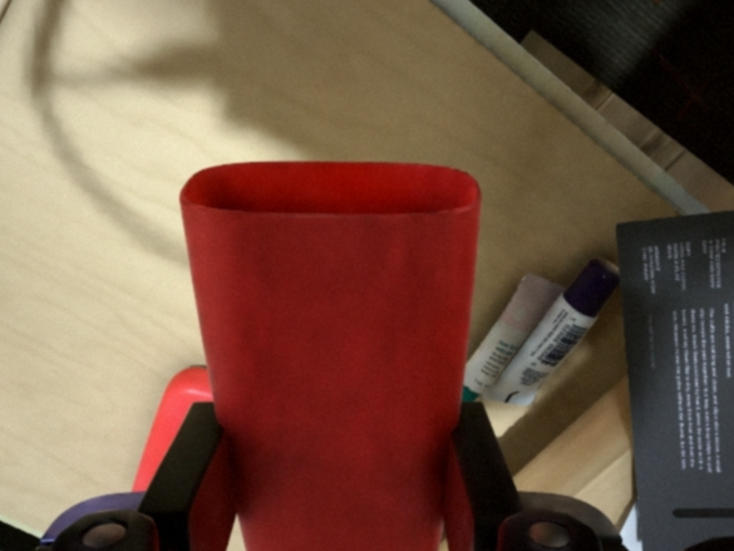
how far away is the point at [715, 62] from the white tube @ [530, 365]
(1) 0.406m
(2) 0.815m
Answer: (2)
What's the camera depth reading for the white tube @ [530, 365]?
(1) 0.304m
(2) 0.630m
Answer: (1)
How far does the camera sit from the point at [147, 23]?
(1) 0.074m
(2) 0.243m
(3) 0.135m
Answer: (2)
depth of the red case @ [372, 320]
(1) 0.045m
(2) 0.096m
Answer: (2)
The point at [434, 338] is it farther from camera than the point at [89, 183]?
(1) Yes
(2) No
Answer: (2)
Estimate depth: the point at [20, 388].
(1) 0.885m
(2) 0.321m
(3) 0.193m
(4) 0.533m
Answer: (2)
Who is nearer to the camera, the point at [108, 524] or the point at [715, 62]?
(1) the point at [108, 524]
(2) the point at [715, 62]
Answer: (1)
